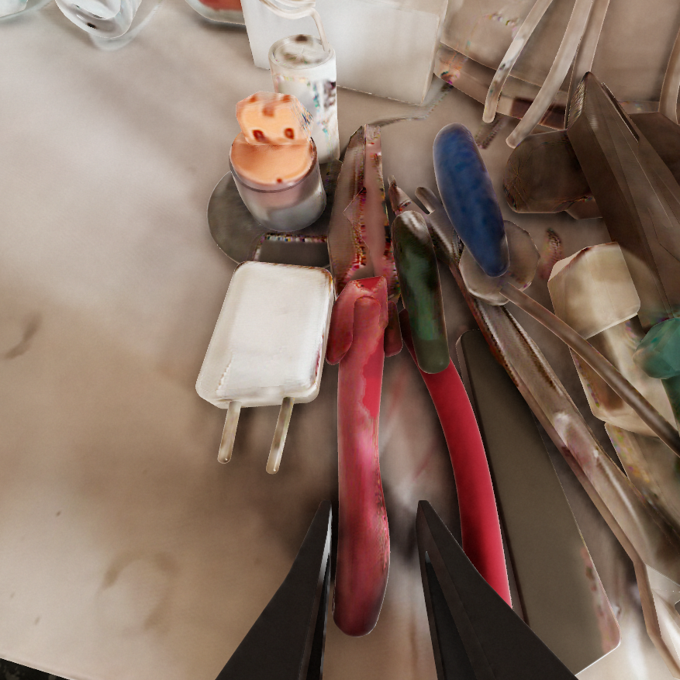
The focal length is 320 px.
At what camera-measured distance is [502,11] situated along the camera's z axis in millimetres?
181

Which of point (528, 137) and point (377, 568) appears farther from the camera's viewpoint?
point (528, 137)

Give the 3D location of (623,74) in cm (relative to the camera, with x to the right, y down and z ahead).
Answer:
(15.2, -14.2, 17.3)

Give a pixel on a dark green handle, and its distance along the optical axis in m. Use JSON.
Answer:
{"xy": [412, 270], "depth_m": 0.136}

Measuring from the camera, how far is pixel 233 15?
0.807 ft

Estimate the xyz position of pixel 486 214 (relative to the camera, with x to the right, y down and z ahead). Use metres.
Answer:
(0.060, -0.051, 0.132)

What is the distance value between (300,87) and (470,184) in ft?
0.276

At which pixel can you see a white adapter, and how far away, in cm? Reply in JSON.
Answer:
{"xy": [249, 330], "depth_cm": 12.6}

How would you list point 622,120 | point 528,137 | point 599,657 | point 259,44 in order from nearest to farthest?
point 599,657
point 622,120
point 528,137
point 259,44

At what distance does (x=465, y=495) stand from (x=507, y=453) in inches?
0.91

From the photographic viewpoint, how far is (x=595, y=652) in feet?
0.301

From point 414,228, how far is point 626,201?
7.6 centimetres

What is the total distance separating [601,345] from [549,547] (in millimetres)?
71

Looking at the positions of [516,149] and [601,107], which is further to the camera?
[516,149]

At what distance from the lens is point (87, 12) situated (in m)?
0.241

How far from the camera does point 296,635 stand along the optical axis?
0.062 m

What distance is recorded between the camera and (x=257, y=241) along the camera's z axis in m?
0.162

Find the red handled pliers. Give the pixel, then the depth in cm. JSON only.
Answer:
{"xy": [361, 295], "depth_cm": 13.3}

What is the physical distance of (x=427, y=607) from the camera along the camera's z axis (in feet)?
0.317

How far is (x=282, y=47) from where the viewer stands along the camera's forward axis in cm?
14.9

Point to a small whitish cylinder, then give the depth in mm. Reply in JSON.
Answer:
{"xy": [289, 62], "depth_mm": 143}

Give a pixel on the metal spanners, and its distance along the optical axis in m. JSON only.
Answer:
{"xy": [659, 567], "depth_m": 0.099}

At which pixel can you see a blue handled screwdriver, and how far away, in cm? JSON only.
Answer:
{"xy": [462, 171], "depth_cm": 14.8}
